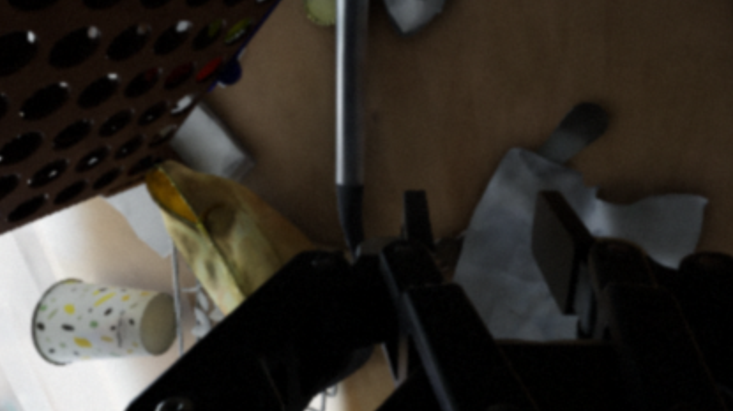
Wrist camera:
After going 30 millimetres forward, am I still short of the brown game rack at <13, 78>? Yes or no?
Yes.

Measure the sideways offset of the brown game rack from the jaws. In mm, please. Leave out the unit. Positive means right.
-181

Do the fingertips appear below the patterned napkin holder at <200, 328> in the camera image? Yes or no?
No.

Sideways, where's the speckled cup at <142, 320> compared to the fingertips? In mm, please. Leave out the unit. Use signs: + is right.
-260

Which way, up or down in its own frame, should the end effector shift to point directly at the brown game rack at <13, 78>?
up

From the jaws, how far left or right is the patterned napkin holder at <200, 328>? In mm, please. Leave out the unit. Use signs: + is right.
-202

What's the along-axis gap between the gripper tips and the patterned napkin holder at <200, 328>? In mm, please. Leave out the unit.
255

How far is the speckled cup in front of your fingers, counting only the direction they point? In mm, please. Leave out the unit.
266

